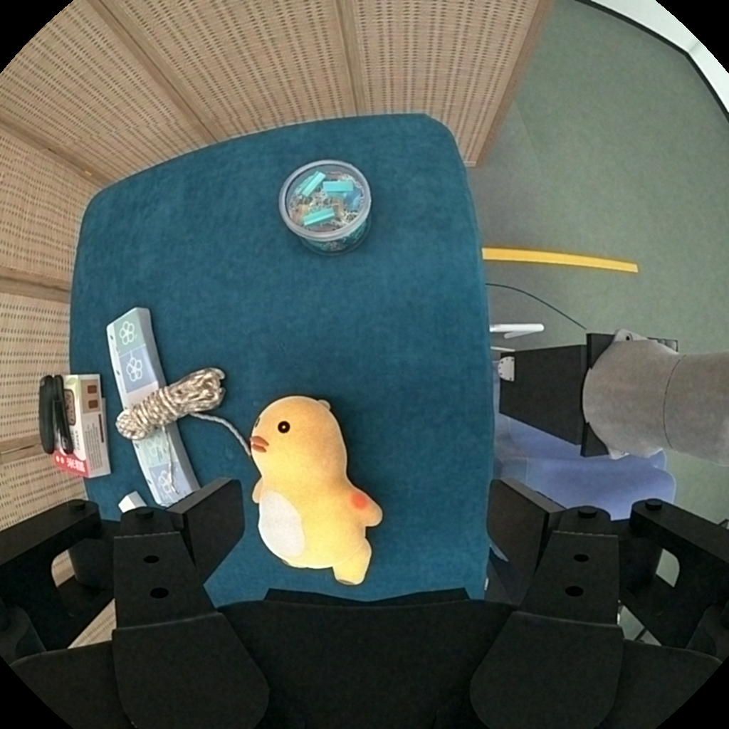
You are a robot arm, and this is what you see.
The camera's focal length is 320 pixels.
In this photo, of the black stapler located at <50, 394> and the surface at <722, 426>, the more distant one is the black stapler located at <50, 394>.
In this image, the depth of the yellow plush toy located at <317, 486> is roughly 29.7 cm.
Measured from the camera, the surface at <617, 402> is 29.9 cm away.
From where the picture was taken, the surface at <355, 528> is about 29.9 cm away.
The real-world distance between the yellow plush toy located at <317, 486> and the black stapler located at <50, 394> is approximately 44.1 cm.
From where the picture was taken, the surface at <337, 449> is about 32.0 cm away.
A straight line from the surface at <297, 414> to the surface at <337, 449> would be 5.5 cm long.
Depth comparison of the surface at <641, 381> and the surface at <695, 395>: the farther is the surface at <641, 381>.
